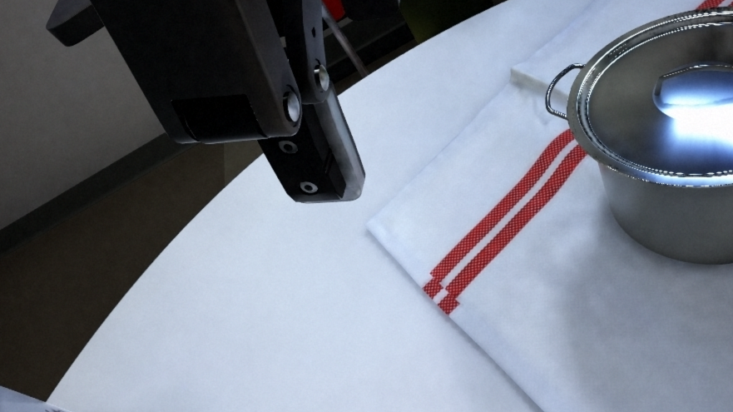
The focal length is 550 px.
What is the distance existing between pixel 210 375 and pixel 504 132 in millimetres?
237

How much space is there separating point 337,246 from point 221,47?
273mm

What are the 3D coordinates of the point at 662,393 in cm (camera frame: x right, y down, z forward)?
(12.1, 7.6, 22.2)

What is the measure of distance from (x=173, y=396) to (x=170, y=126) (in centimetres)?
29.2

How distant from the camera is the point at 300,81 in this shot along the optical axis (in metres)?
0.12

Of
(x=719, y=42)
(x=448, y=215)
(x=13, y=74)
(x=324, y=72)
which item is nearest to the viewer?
(x=324, y=72)

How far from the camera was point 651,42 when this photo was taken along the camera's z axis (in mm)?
241

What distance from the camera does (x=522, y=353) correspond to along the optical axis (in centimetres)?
25.9

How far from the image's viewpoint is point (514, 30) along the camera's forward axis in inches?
15.79

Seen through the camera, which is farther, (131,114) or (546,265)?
(131,114)

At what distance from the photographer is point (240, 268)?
391 millimetres

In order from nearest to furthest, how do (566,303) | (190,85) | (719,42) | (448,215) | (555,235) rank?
1. (190,85)
2. (719,42)
3. (566,303)
4. (555,235)
5. (448,215)

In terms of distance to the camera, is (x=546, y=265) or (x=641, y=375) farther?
(x=546, y=265)

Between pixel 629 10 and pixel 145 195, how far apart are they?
6.236 feet

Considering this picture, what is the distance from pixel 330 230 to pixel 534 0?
23.1 centimetres

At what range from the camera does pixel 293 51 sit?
0.11m

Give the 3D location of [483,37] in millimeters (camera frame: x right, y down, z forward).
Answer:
(89, -127, 413)

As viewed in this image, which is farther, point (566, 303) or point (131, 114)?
point (131, 114)

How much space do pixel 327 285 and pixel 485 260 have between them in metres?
0.10

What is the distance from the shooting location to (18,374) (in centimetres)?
172.5

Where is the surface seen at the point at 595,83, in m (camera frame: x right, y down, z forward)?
(0.101, -0.054, 0.241)

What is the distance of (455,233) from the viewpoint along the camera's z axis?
0.32m

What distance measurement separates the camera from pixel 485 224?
312mm
